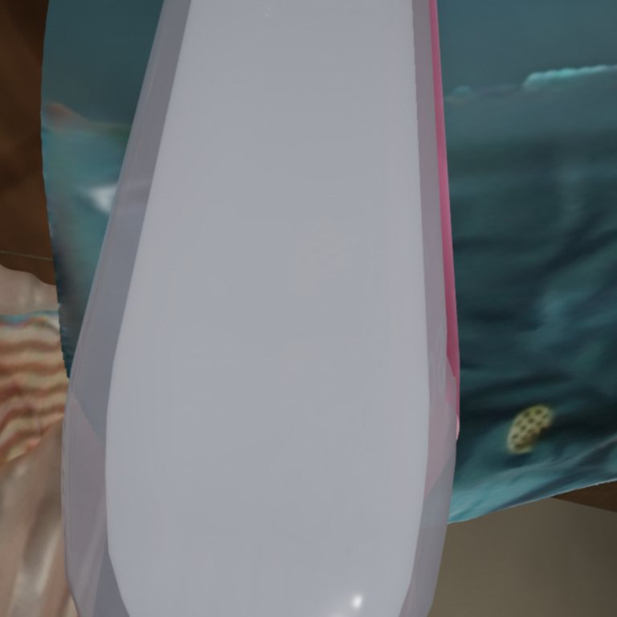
Q1. Give me the depth of the spot at pixel 2,51. No need to be exact. Say it as you would aloud.
A1. seventy-four centimetres

Q2. quick q: the spot at pixel 37,223 farther from cam than the spot at pixel 14,20? Reply YES or NO.
A2. YES

Q3. What distance separates the spot at pixel 29,145 from the spot at pixel 14,20? No need to be exact. Say it as you would aloud.
A3. nineteen centimetres

Q4. In this picture, how far from the camera is the spot at pixel 45,277? No need to be exact. Say it as you would aloud.
A4. one hundred fourteen centimetres

Q5. Is the spot at pixel 439,137 nearer the camera than the spot at pixel 29,145 is? Reply YES or NO.
A5. YES

Q6. Let me check the distance from the spot at pixel 5,153 to the spot at pixel 37,223. No need to be exact. Say it as you would aloud.
A6. fifteen centimetres

Q7. Estimate depth: the spot at pixel 5,153. No need to be exact. Say it as you would aloud.
A7. eighty-eight centimetres

